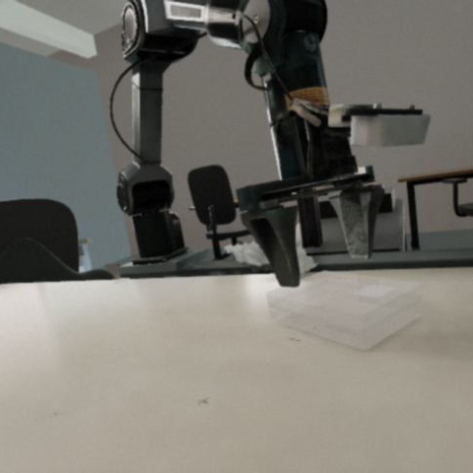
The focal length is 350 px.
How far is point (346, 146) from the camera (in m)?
0.31
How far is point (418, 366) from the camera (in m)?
0.24
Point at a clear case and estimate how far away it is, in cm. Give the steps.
Position in the image: (311, 306)
Edge pixels: (267, 300), (414, 319)
Span in the image = √((414 − 267)² + (319 − 300)²) = 148 px
Real span ≈ 12.9 cm
Depth = focal length × real span / span in the image = 350 × 12.9 / 148 = 30.5 cm
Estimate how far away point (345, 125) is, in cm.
28.5
